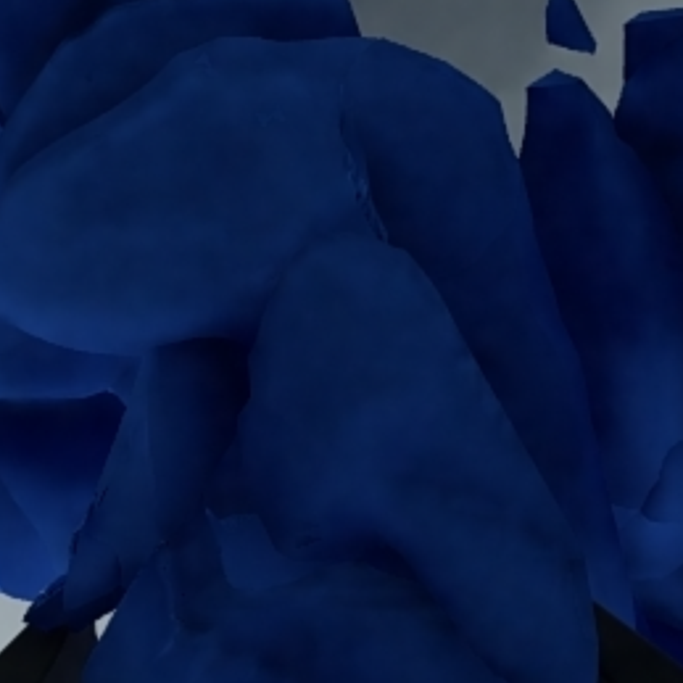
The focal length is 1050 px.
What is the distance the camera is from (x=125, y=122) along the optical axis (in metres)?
0.095

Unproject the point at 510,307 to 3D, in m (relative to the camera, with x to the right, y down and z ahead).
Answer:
(0.018, -0.004, 0.115)

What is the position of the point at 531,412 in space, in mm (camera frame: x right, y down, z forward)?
(21, 8, 115)

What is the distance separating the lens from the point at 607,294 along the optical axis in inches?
5.41

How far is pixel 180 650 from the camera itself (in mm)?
82

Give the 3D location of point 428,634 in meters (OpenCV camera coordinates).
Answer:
(0.007, 0.023, 0.083)

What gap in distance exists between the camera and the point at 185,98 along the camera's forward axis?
9.6 centimetres

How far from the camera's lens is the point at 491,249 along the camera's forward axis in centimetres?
11.2

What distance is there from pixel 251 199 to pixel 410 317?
19 mm

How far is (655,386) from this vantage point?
13.8 cm

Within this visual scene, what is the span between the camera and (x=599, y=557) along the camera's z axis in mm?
129

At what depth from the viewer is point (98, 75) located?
0.119 m

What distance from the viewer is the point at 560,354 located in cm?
11.8
